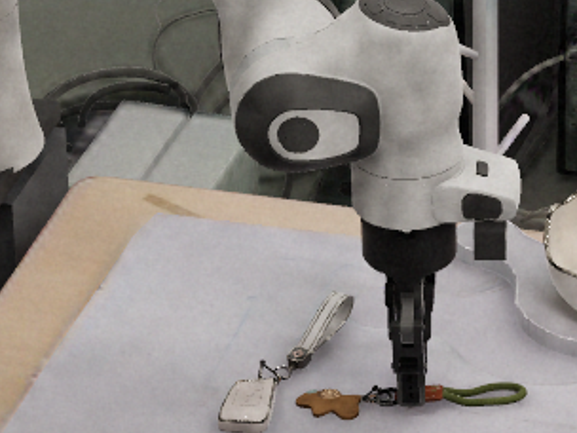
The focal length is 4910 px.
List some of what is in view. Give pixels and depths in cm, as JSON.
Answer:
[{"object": "white car key fob", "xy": [241, 407], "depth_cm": 390.5}, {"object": "green cord keychain", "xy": [348, 405], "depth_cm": 392.6}]

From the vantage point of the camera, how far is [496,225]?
149.97 inches

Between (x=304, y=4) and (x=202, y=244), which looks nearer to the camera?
(x=304, y=4)

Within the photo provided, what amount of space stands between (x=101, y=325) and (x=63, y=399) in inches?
4.59

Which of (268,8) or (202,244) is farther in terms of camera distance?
(202,244)

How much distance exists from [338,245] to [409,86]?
0.432 m

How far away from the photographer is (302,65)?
3.740m

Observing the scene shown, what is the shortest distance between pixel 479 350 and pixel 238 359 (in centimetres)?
19.7

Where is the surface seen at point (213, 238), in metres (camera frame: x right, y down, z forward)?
(-0.064, 0.019, 4.169)

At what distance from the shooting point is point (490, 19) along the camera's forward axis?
4.015 metres

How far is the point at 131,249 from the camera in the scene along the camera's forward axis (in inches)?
163.62

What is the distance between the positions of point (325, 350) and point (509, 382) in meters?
0.162

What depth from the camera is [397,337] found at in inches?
150.81

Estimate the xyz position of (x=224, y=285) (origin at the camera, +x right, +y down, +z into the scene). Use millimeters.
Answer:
(-53, 58, 4100)

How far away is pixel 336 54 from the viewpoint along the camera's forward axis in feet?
12.266

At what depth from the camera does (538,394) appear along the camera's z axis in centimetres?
394.1

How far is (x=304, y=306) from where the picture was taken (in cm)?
406.8
